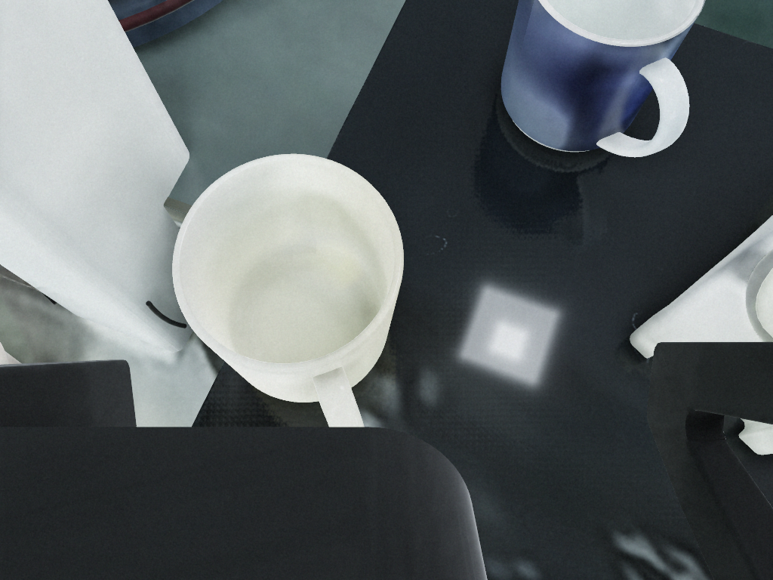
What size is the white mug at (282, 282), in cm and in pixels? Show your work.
True span: about 9.2 cm
Endpoints: (255, 387), (316, 156)
Span in the image = sqrt((316 - 255)^2 + (387 - 156)^2) = 239 px
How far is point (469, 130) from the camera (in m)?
0.381
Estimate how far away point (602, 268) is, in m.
0.355
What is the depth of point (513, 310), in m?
0.348
